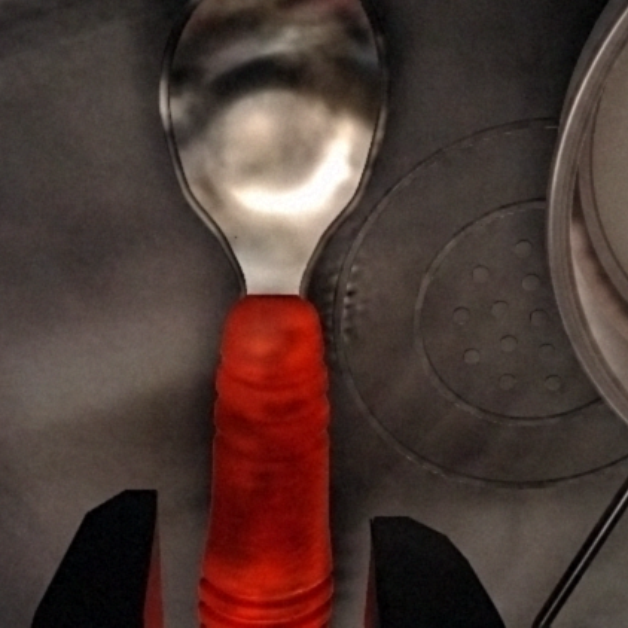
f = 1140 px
Operator: how far to the spoon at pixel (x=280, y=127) from the fingertips
Robot: The gap is 6.3 cm.
Operator: how far to the spot at pixel (x=377, y=165) from the fingertips
Robot: The gap is 6.0 cm.
